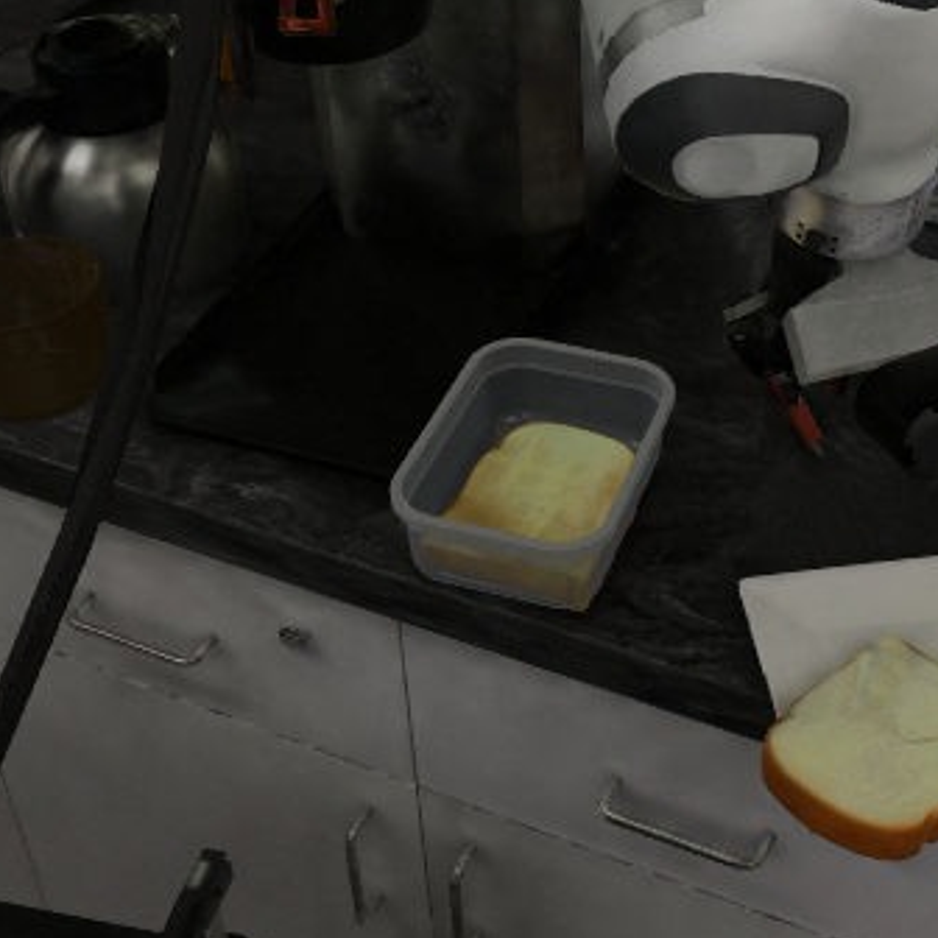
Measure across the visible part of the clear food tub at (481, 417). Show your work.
Real size ≈ 13.4 cm
Opposite edges: (429, 421), (633, 512)
Size in pixels = sqrt((633 - 429)^2 + (512 - 421)^2) = 223 px
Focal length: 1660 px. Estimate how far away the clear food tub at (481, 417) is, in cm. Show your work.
Depth = focal length * real size / size in pixels = 1660 * 13.4 / 223 = 99.7 cm
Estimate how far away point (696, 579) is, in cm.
98.8
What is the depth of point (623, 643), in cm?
94.5
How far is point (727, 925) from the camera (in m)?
1.07
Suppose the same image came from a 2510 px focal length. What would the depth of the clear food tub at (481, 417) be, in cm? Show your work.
Depth = focal length * real size / size in pixels = 2510 * 13.4 / 223 = 150.8 cm
